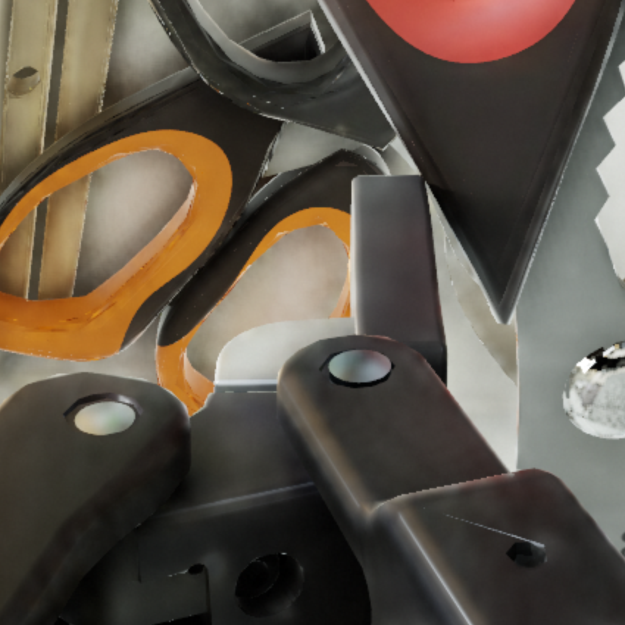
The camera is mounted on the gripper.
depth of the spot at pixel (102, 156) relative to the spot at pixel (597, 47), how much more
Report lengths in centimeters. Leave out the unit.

20.5

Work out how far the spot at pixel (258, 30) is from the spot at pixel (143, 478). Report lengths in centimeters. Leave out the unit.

25.9

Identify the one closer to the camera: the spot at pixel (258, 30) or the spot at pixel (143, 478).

spot at pixel (143, 478)

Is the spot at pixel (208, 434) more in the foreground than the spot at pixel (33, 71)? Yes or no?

Yes.

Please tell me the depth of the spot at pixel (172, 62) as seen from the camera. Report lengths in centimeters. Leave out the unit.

36.7

